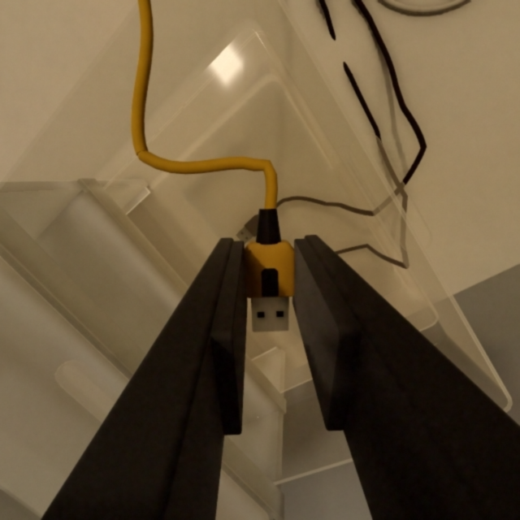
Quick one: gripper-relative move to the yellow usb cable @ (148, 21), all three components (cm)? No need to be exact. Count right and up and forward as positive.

[-3, 7, 2]

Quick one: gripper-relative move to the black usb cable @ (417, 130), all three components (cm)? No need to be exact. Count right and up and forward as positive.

[10, 5, 10]

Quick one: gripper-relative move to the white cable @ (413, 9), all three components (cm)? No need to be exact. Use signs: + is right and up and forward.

[10, 12, 14]

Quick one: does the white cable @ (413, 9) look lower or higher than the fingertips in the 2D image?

higher

